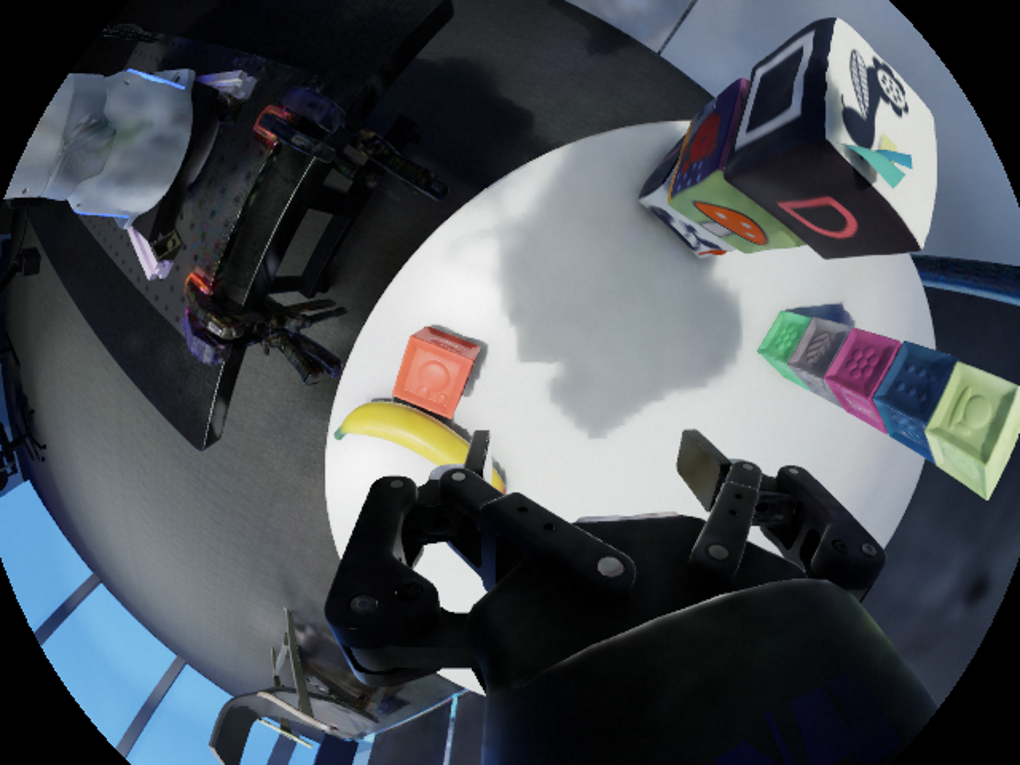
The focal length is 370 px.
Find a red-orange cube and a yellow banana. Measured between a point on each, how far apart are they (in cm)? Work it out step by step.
Red-orange cube: at (429, 365), depth ≈ 28.9 cm
Yellow banana: at (423, 427), depth ≈ 32.6 cm
Gap across the image ≈ 5.6 cm
Depth gap = 32.6 - 28.9 = 3.7 cm
Straight-line distance = √(gap across the image² + depth gap²) = √(5.6² + 3.7²) = 6.7 cm
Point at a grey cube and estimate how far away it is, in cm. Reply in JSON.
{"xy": [818, 343], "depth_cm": 24.5}
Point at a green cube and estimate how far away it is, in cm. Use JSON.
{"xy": [796, 325], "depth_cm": 28.3}
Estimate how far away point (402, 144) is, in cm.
82.2
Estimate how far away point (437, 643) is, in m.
0.061
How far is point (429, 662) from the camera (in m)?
0.061
